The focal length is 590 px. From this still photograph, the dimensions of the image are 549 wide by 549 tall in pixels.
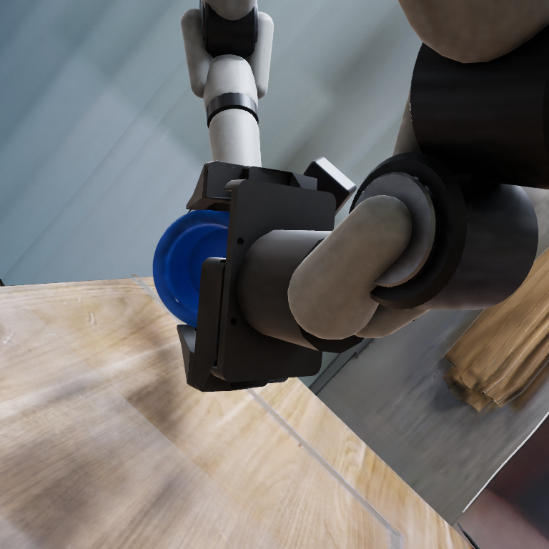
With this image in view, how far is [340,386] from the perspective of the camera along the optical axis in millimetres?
2163

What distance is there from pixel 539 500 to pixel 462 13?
1070 millimetres

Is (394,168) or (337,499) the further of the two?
(337,499)

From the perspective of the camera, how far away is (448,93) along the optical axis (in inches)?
7.63

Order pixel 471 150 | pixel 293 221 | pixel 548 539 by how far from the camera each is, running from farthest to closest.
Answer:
1. pixel 548 539
2. pixel 293 221
3. pixel 471 150

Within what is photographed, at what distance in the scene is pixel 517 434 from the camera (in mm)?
2044

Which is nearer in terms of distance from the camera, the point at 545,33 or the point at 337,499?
the point at 545,33

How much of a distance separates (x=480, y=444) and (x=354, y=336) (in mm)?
1991

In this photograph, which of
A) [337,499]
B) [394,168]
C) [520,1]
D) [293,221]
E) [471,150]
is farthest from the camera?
[337,499]

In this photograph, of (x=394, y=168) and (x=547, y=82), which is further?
(x=394, y=168)

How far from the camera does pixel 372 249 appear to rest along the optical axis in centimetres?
20.6

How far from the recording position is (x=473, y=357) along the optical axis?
76.76 inches

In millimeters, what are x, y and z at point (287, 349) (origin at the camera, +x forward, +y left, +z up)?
(319, -7, -40)

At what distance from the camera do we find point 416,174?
211 millimetres

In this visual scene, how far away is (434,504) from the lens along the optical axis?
2.103 meters

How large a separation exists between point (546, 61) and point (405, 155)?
6.1cm

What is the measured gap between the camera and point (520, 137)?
0.179 meters

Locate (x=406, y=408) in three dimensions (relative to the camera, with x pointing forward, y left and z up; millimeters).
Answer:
(2117, -470, -478)

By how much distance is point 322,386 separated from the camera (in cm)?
215.6

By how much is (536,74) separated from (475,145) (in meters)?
0.031

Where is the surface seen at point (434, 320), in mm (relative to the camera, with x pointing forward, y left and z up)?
(2092, -563, -162)

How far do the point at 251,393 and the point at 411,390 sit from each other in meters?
1.473

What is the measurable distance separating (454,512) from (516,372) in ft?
1.840
